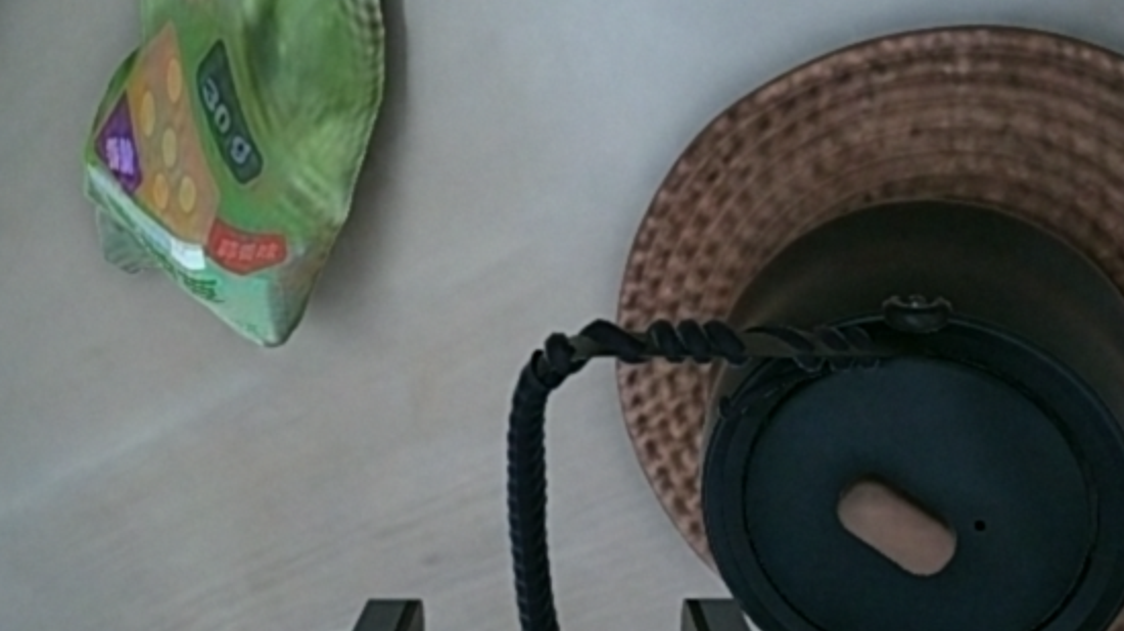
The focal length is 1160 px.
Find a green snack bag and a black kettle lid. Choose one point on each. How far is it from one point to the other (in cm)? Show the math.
Green snack bag: pixel (246, 70), depth ≈ 27.8 cm
Black kettle lid: pixel (916, 531), depth ≈ 20.4 cm
Offset across the image ≈ 17.1 cm
Depth offset = 27.8 - 20.4 = 7.4 cm
Total distance = sqrt(offset across the image^2 + depth offset^2) = sqrt(17.1^2 + 7.4^2) = 18.6 cm
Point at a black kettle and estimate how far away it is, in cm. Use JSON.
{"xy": [1092, 368], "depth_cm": 19.9}
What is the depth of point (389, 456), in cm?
33.0
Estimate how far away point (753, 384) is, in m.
0.212
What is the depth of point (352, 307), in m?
0.319
